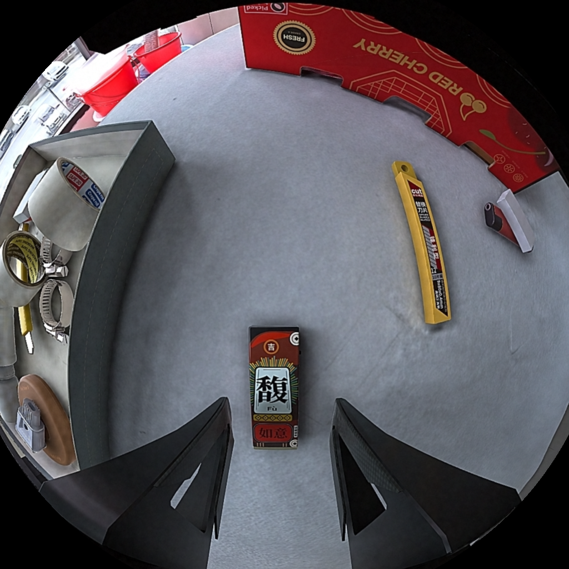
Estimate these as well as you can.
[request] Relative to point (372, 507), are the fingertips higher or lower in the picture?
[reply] Higher.
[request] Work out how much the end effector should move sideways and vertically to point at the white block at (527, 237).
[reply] Right: 7.9 in and up: 3.4 in.
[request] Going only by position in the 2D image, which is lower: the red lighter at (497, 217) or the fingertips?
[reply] The fingertips.
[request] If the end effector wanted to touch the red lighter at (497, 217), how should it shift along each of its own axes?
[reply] Right: 6.7 in, up: 3.9 in and forward: 2.0 in.
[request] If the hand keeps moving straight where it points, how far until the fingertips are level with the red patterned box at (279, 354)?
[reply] Approximately 0.8 in.
